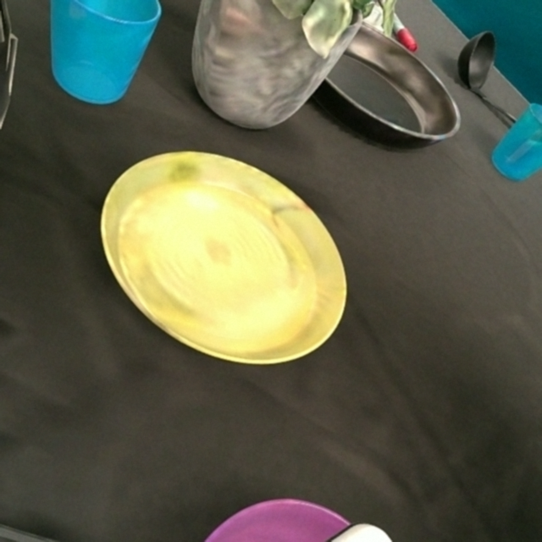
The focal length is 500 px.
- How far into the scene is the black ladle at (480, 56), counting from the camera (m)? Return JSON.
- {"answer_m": 0.847}
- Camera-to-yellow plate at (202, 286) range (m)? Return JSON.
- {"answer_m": 0.344}
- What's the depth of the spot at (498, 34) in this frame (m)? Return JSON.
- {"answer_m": 0.976}
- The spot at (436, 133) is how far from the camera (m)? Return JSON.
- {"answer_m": 0.632}
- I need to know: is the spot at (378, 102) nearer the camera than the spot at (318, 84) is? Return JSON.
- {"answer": false}
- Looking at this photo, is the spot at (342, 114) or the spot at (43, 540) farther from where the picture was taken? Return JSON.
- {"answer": "spot at (342, 114)"}
